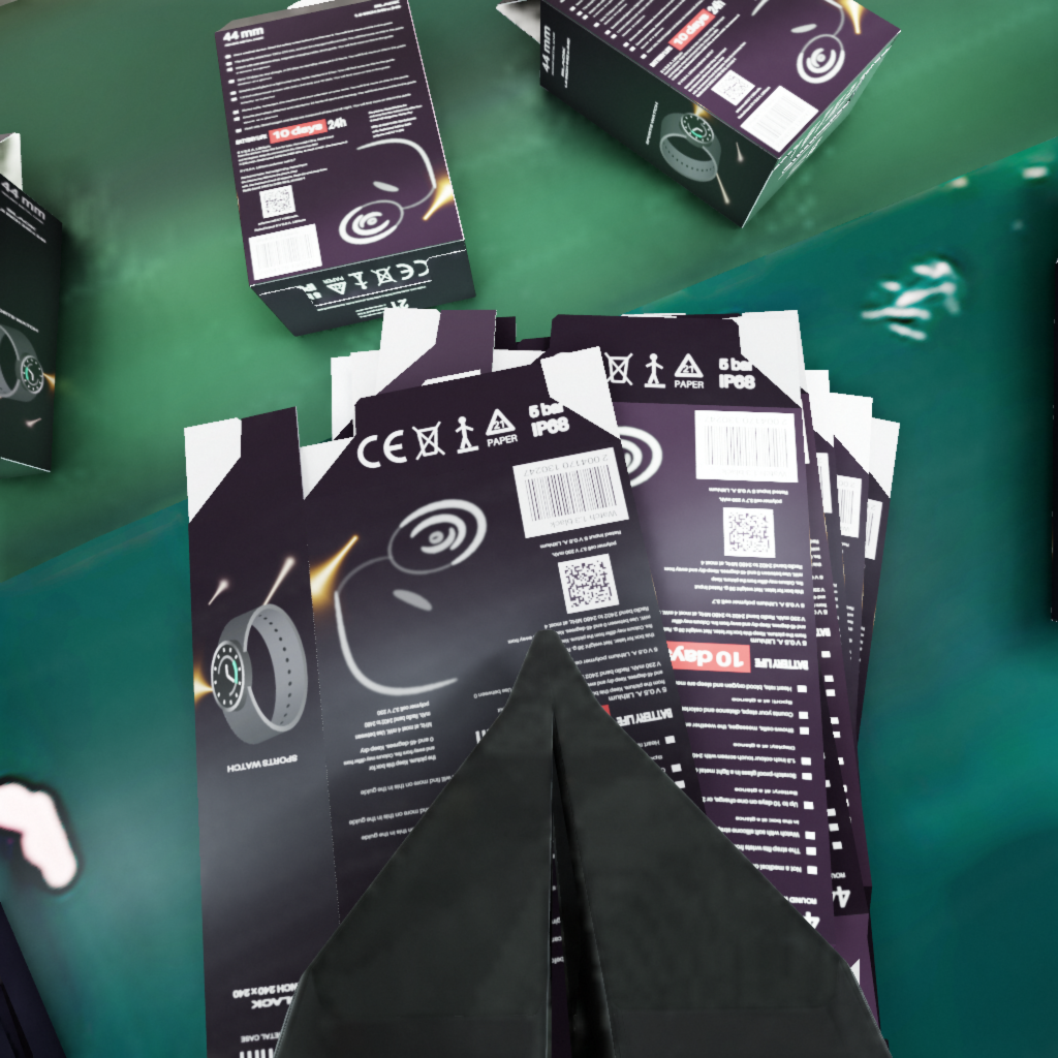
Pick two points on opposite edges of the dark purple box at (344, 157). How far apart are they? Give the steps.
Real size ≈ 10.1 cm
Endpoints: (234, 182), (439, 137)
Apparent size = sqrt((439 - 234)^2 + (182 - 137)^2) = 210 px
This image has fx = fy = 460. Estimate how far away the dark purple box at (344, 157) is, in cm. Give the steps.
Distance = focal length * real size / apparent size = 460 * 10.1 / 210 = 22.1 cm
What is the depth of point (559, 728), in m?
0.066
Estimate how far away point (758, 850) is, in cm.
12.4
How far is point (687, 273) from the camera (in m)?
0.251
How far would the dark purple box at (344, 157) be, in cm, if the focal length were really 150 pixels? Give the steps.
Distance = focal length * real size / apparent size = 150 * 10.1 / 210 = 7.2 cm
